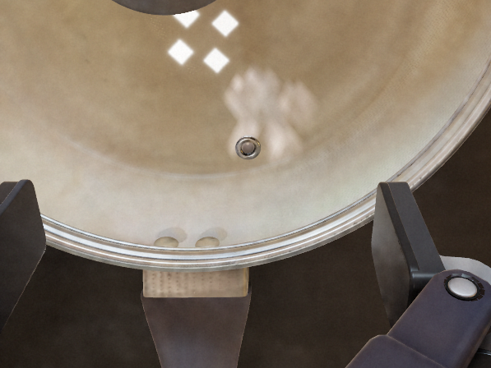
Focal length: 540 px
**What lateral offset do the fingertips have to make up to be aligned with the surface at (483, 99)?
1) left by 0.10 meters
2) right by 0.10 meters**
2

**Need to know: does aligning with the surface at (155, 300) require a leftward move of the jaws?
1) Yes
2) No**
1

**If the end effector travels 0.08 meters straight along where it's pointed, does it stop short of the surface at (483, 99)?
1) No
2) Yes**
1

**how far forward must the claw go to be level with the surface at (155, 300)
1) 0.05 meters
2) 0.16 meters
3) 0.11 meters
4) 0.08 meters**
1

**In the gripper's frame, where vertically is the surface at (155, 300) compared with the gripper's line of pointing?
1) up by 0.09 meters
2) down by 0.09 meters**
2

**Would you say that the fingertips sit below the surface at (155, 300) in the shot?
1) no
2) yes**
1

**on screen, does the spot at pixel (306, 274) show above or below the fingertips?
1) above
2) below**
2

